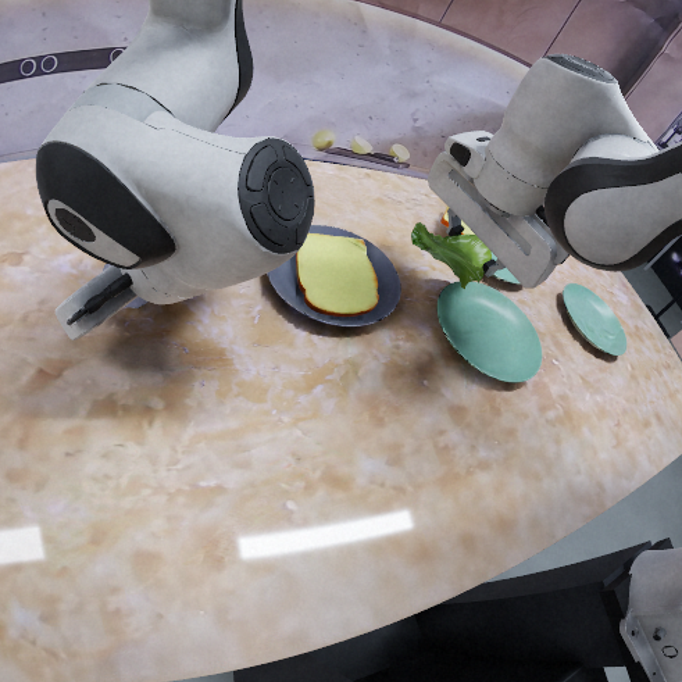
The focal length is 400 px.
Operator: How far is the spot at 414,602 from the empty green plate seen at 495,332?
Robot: ~15.2 in
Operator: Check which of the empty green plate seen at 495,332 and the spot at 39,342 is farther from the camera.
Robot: the empty green plate seen at 495,332
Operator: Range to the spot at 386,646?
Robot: ~28.8 in
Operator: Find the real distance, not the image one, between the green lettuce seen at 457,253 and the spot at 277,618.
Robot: ~18.0 in
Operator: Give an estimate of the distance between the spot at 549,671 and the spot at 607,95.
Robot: ~28.2 in
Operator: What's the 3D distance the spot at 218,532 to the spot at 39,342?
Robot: ~10.8 in
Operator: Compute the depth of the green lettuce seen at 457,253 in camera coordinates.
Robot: ~19.3 in
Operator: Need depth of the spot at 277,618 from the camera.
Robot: ~10.5 in
